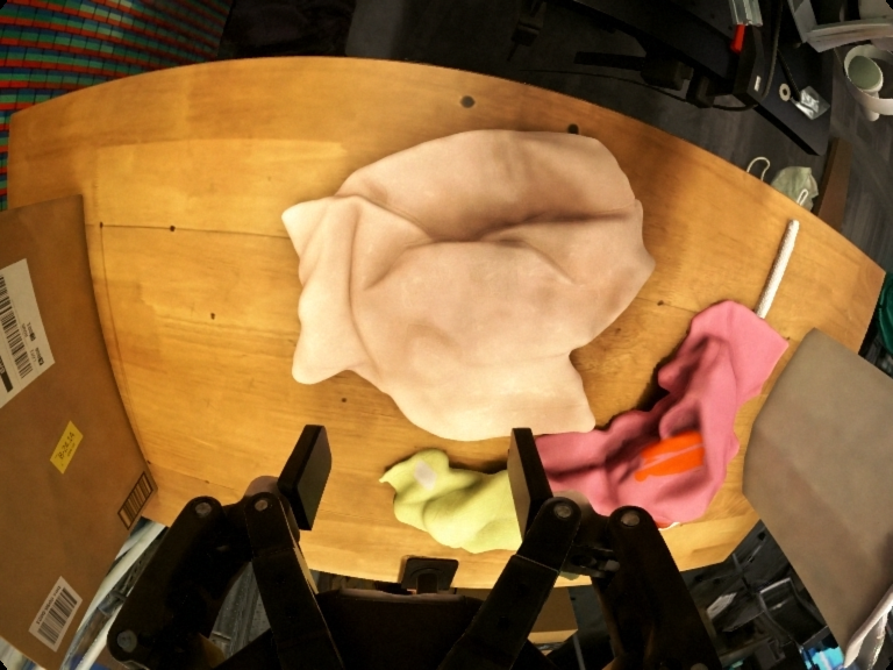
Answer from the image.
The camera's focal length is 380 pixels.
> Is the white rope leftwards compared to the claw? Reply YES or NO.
NO
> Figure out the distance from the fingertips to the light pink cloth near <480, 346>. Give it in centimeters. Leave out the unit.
10.2
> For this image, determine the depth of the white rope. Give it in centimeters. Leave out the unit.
28.6
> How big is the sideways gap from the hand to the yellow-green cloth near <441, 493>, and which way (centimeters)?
0.6 to the right
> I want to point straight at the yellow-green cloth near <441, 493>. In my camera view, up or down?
down
